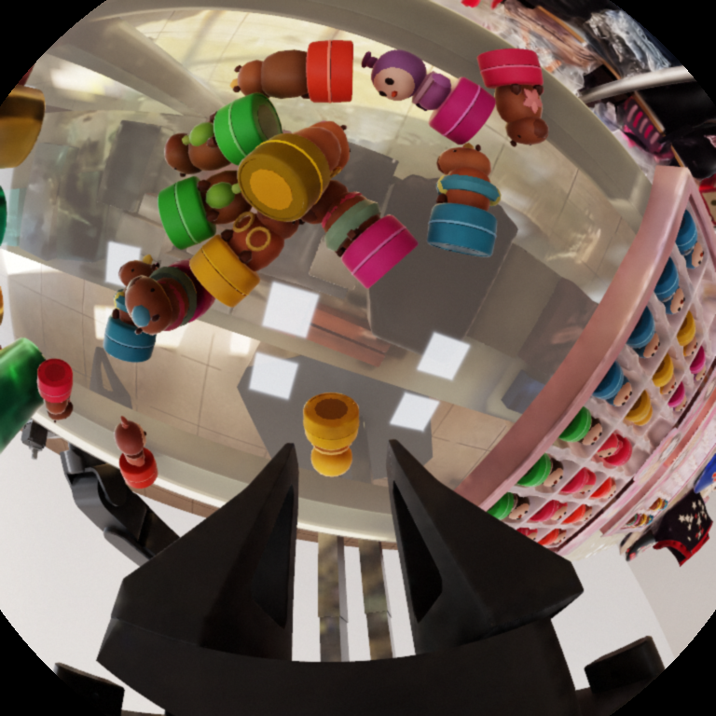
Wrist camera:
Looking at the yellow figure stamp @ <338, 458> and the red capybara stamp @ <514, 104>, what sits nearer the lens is the red capybara stamp.
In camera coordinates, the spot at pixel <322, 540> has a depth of 609 mm.
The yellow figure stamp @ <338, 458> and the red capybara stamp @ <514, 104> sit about 153 mm from each other.
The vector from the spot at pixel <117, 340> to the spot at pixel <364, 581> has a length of 632 mm.
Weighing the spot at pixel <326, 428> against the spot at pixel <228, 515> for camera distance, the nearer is the spot at pixel <228, 515>.
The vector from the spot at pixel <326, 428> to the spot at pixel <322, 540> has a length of 643 mm.
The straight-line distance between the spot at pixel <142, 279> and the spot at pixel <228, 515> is 68 mm.
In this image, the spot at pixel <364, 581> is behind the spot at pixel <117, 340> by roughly 416 mm.
